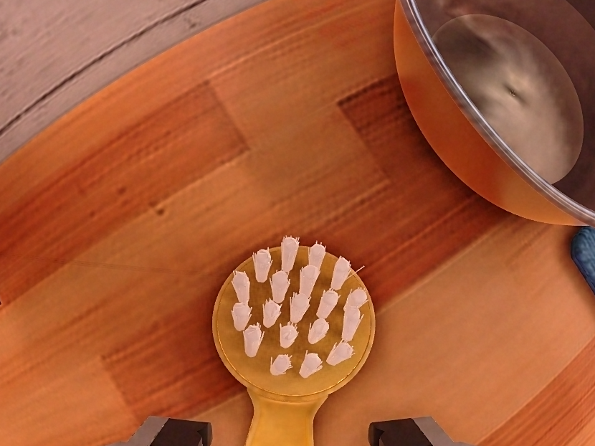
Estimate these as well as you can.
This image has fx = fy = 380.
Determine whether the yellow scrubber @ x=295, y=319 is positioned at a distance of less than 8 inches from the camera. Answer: Yes.
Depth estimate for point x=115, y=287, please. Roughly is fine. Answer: 4 inches.
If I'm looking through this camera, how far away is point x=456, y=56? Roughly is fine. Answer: 5 inches.
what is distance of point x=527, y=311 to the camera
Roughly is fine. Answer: 4 inches.
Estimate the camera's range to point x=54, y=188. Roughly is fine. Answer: 4 inches.
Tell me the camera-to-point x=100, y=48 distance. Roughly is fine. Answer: 4 inches.
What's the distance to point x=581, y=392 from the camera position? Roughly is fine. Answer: 4 inches.
